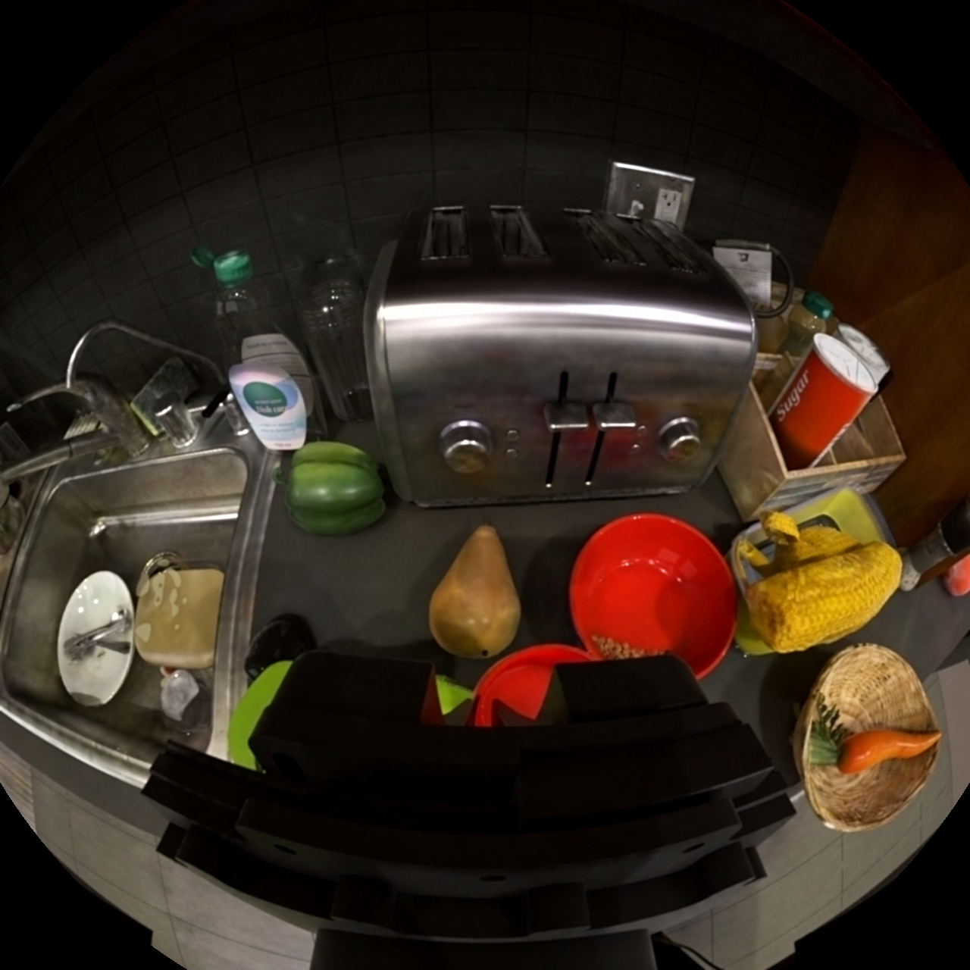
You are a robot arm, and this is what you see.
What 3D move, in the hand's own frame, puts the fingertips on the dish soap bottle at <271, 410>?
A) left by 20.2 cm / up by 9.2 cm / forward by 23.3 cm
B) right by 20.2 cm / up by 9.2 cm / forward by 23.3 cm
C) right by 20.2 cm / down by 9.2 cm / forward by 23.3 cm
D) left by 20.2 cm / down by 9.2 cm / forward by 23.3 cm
A
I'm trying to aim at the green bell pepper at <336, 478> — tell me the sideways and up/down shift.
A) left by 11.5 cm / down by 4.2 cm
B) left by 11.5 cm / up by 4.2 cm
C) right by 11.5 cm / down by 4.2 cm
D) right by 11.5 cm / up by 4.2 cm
B
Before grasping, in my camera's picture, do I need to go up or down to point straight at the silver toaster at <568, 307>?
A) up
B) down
A
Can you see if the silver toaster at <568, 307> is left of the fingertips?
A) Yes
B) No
B
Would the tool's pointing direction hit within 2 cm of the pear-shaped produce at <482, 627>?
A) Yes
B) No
B
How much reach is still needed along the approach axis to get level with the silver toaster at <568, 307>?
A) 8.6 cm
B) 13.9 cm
B
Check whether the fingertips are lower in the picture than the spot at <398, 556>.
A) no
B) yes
B
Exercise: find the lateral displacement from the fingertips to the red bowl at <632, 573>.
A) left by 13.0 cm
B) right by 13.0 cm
B
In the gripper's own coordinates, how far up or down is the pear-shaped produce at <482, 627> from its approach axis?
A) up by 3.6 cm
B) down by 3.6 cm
B
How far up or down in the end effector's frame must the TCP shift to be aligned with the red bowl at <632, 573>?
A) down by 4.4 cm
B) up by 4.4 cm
A
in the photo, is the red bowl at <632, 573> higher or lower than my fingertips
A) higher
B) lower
A
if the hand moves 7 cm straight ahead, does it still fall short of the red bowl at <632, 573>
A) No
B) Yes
B
